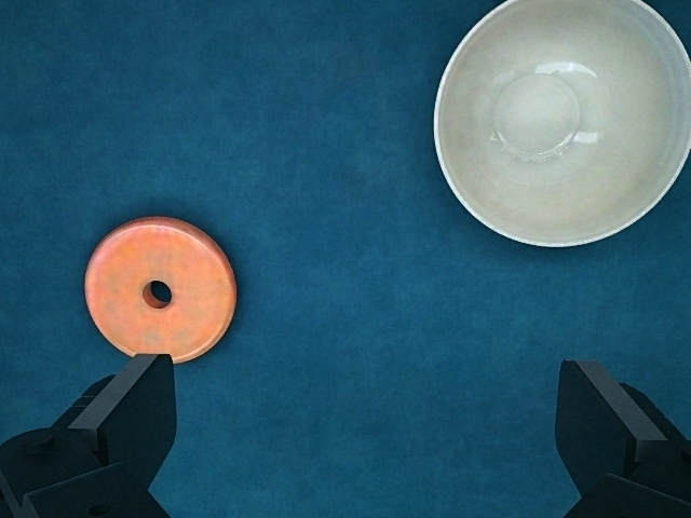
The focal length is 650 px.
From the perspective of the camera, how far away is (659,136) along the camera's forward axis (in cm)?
31.9

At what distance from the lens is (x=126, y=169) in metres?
0.376

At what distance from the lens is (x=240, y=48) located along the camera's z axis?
0.357 meters

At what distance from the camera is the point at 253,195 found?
0.375 m

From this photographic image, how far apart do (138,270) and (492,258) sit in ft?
0.667

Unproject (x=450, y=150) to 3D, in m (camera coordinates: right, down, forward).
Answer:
(0.054, -0.055, 0.332)

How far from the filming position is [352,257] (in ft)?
1.248

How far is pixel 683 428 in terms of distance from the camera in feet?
1.291

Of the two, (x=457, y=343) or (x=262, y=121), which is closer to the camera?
(x=262, y=121)

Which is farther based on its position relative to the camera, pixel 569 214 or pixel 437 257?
pixel 437 257

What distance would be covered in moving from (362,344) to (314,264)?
0.056m

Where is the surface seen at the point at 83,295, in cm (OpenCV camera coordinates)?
(-15.8, 2.2, 39.5)

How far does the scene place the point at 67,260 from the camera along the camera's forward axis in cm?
39.0

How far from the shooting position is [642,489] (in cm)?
8.2

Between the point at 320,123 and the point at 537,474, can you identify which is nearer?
the point at 320,123

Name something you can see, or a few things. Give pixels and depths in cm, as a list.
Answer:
- cream bowl (518, 130): 35.4 cm
- orange ring toy (206, 274): 37.2 cm

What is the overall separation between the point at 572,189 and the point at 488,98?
0.066 m

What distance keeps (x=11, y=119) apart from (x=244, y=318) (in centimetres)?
17.5
